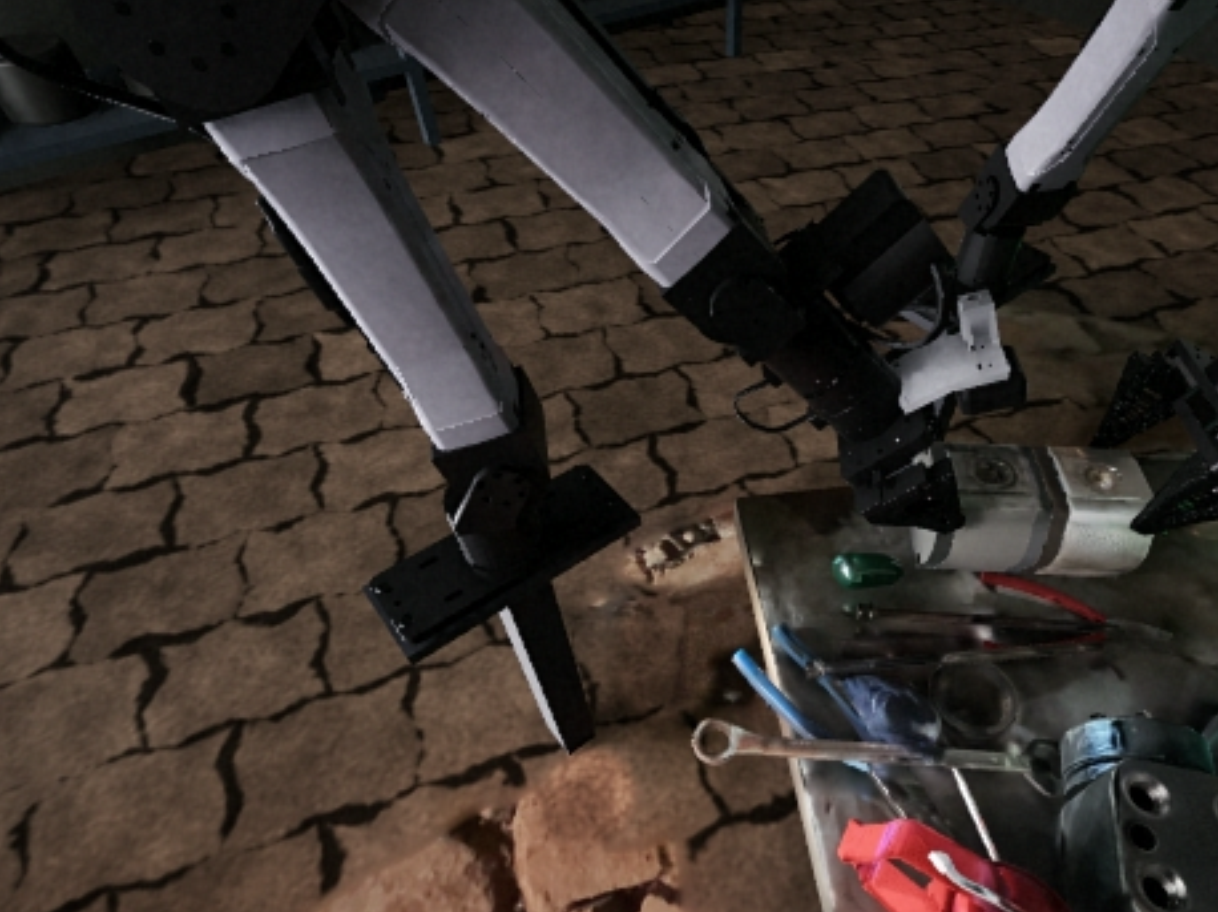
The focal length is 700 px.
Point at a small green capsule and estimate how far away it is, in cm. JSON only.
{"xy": [886, 575], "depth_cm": 55.1}
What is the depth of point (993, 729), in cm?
48.6
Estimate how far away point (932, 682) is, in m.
0.51
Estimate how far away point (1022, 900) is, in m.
0.35
